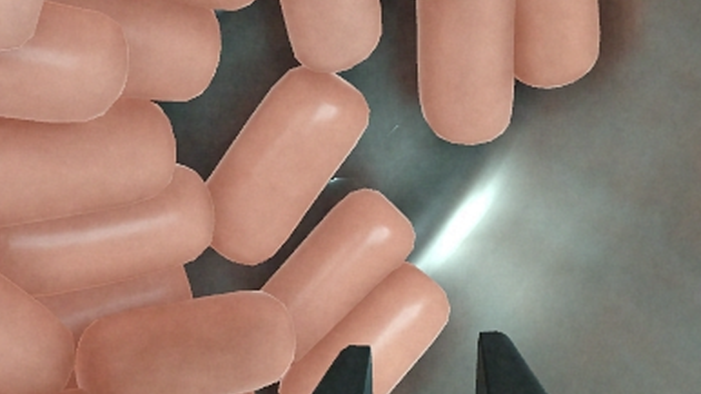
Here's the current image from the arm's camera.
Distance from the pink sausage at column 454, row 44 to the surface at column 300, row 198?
about 1.6 inches
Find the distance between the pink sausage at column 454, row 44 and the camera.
about 7.1 inches
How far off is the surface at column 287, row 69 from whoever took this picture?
about 7.4 inches
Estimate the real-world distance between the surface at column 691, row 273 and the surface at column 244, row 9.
about 3.9 inches
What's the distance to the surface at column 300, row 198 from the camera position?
about 7.2 inches
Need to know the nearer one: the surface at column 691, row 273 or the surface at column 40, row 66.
the surface at column 40, row 66
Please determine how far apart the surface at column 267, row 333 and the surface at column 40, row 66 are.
about 2.7 inches
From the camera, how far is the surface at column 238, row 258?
about 7.3 inches
